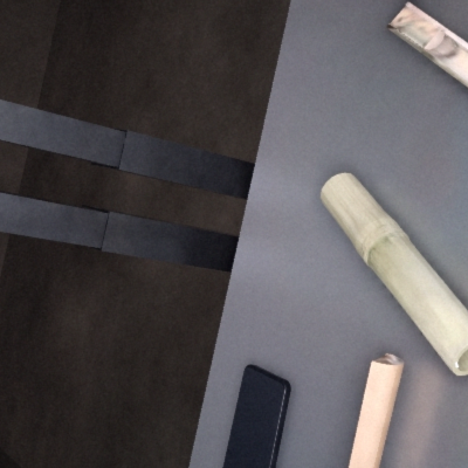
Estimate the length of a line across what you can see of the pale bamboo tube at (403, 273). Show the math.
True size ≈ 4.0 cm
Edge pixels: (387, 287), (423, 258)
Size in the image = √((423 − 387)² + (287 − 258)²) = 46 px
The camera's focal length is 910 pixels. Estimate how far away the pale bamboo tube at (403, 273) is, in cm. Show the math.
Depth = focal length × true size ÷ size in the image = 910 × 4.0 ÷ 46 = 79.1 cm
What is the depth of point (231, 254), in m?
1.142
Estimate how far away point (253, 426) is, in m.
0.956
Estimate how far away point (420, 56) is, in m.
0.870
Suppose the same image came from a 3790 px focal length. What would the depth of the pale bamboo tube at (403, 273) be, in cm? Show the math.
Depth = focal length × true size ÷ size in the image = 3790 × 4.0 ÷ 46 = 329.6 cm
